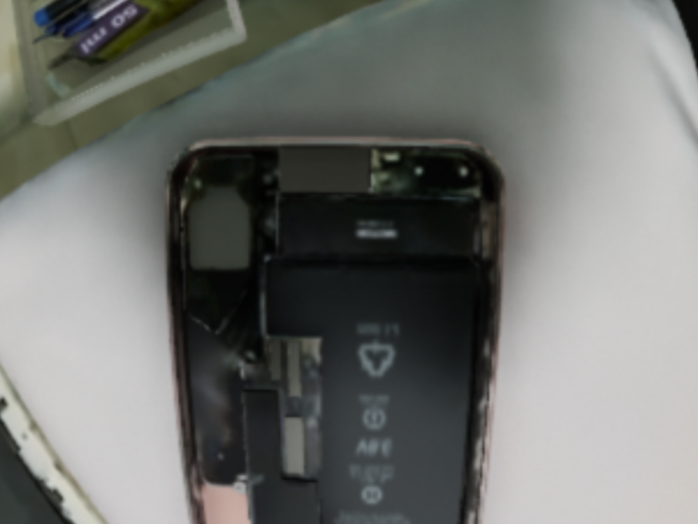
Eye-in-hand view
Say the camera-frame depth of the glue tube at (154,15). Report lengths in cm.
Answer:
About 34.4cm.
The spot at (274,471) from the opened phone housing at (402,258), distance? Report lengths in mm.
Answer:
About 61mm.
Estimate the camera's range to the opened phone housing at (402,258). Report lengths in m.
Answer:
About 0.122m.
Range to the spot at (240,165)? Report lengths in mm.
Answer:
About 122mm.
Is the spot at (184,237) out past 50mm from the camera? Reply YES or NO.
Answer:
YES.
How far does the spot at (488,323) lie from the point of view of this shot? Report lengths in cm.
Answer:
About 12.3cm.
